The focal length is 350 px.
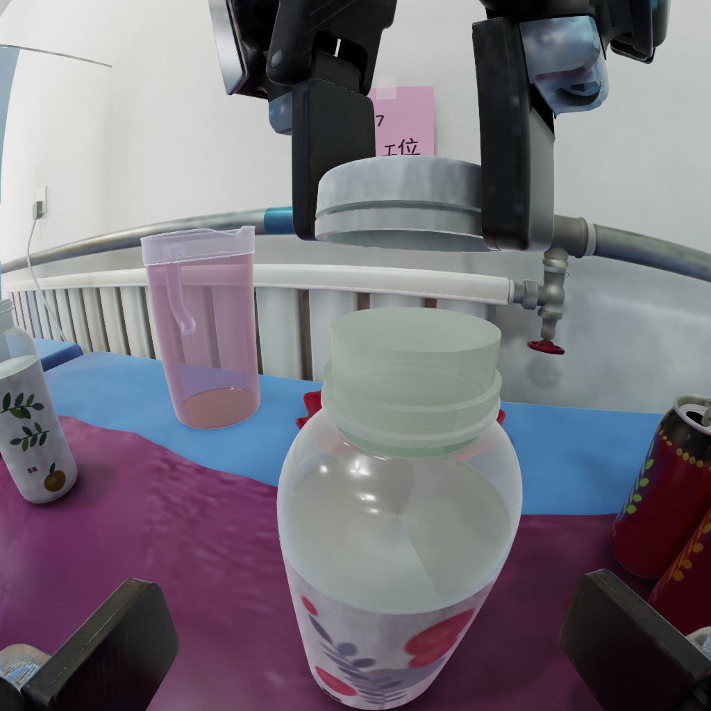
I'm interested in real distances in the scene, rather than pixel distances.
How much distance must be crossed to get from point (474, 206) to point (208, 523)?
256 millimetres

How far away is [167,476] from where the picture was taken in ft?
0.858

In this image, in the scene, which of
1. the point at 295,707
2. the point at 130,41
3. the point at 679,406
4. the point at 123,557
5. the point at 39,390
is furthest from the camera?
the point at 130,41

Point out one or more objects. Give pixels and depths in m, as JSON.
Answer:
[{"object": "white cap bottle", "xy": [416, 499], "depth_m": 0.057}, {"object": "translucent pink jug", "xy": [201, 277], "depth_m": 0.286}]

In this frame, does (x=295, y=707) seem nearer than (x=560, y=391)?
Yes

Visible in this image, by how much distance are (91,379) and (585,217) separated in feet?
2.563

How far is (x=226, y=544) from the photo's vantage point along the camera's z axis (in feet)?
0.656

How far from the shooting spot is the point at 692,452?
4.49 inches

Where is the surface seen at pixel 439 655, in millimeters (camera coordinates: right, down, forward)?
(25, 90, 75)

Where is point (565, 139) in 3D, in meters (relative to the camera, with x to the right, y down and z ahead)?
(0.279, -0.287, 0.339)

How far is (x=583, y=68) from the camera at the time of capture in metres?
0.028

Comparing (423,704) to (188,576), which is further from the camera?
(188,576)

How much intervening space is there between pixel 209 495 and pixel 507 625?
0.757 ft

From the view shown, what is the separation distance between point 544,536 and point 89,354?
2.619 ft

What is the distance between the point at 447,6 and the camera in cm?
30.7

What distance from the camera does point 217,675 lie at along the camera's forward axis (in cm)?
11.1

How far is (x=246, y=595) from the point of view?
16.3cm

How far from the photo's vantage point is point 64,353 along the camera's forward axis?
58.6 cm
